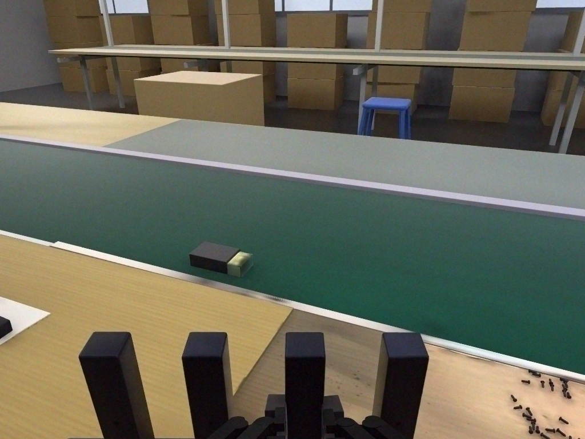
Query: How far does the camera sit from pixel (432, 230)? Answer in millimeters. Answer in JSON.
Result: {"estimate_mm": 603}
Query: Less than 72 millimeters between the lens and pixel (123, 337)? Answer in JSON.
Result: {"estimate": false}
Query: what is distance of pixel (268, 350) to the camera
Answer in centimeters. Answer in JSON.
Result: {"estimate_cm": 38.3}
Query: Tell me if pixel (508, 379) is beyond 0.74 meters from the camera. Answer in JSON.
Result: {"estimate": false}
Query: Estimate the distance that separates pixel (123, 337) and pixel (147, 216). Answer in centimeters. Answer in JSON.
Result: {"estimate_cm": 50.6}
